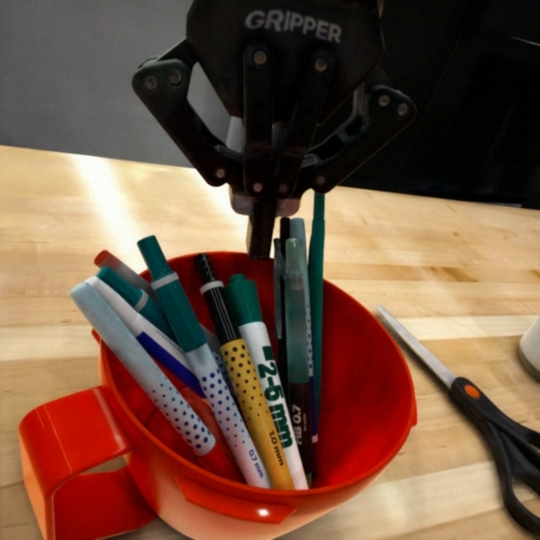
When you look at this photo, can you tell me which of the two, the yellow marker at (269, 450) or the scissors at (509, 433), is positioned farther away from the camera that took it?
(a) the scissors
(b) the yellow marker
(a)
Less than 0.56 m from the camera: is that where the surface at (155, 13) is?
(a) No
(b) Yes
(a)
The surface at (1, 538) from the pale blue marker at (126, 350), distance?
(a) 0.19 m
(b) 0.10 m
(b)
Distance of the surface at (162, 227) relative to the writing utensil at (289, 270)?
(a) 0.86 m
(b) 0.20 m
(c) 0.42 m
(b)
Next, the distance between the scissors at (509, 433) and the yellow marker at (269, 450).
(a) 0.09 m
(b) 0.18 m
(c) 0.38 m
(b)
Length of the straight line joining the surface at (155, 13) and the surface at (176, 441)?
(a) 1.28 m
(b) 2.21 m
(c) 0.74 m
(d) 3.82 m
(a)
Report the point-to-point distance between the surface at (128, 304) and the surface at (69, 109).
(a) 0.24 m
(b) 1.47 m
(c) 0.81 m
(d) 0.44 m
(b)
